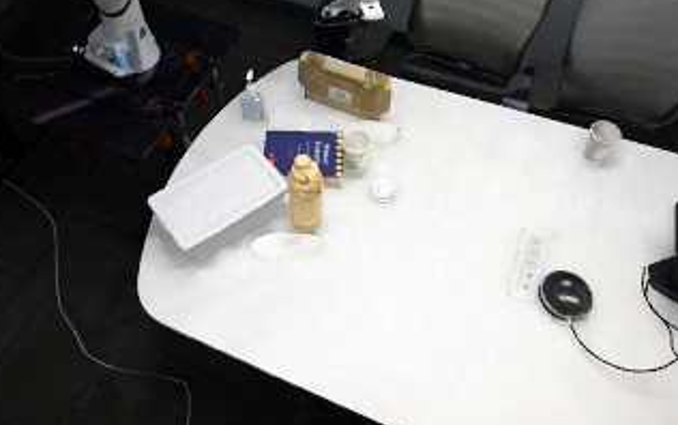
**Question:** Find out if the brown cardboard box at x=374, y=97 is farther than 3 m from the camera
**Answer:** no

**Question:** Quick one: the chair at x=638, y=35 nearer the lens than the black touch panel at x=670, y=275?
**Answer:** no

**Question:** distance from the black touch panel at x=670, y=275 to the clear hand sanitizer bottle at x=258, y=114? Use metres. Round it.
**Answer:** 1.3 m

